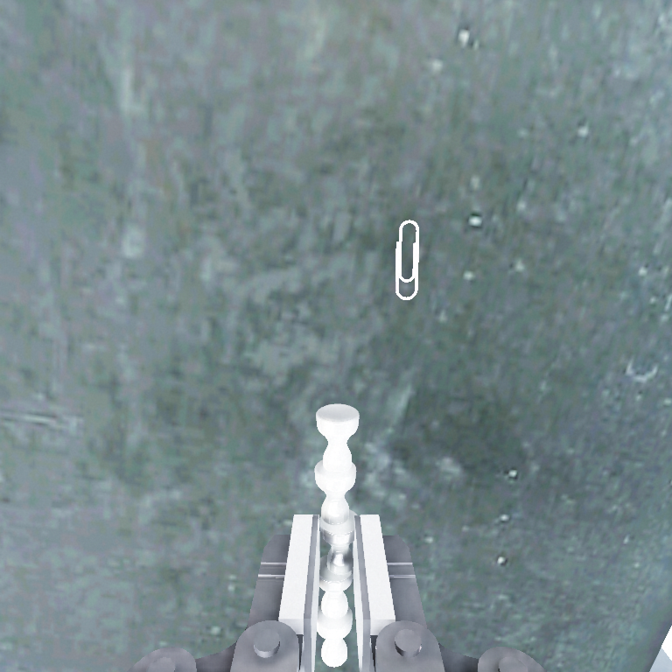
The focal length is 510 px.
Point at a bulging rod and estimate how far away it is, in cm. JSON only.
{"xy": [337, 469], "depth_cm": 13.1}
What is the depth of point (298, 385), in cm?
18.8
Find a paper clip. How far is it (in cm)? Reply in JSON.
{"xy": [416, 255], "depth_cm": 17.4}
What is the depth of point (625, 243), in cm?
17.6
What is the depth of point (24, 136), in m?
0.16
